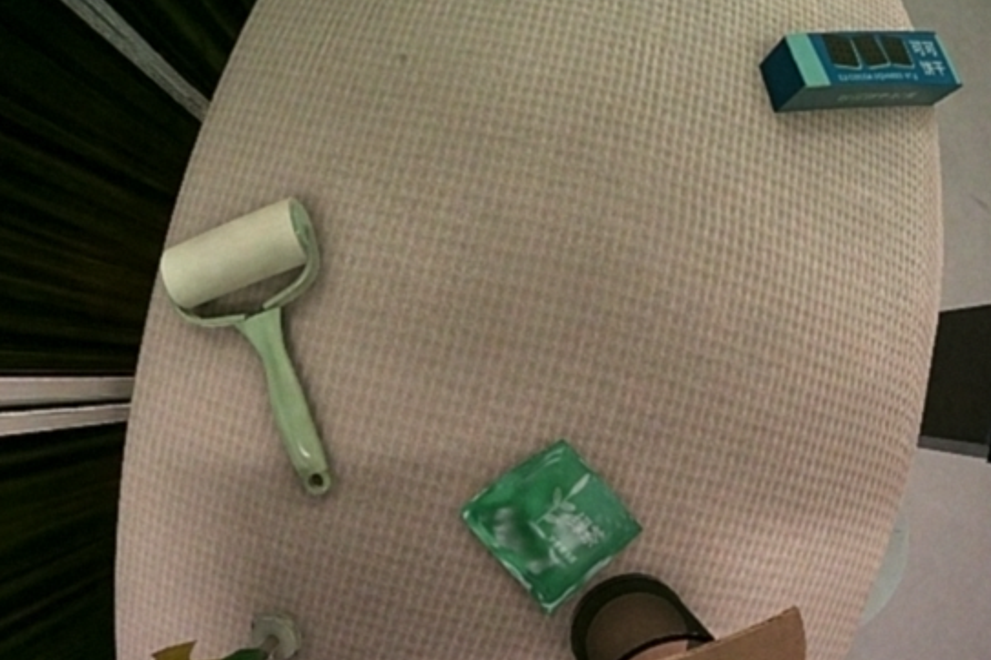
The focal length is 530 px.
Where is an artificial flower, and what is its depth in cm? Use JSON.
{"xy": [280, 628], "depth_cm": 32.3}
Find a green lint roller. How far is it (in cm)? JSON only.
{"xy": [223, 265], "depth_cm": 30.6}
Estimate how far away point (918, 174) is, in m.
0.338
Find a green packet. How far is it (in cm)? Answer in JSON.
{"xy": [552, 555], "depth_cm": 32.2}
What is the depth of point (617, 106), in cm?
34.7
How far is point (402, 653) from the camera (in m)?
0.331
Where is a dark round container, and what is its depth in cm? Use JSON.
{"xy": [641, 602], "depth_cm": 28.1}
